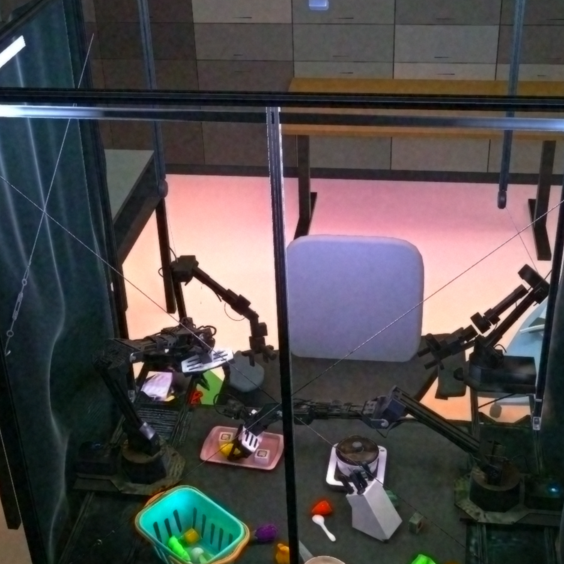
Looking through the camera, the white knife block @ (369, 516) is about 2.43m away.
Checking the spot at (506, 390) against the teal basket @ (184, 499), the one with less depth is the teal basket @ (184, 499).
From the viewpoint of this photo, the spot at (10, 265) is 2.04m away.
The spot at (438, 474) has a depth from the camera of 2.65m.
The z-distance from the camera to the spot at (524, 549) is 2.42m.
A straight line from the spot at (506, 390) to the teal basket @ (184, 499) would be 1.05m long.
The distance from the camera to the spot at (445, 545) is 2.43m.
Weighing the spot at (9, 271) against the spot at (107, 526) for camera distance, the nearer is the spot at (9, 271).
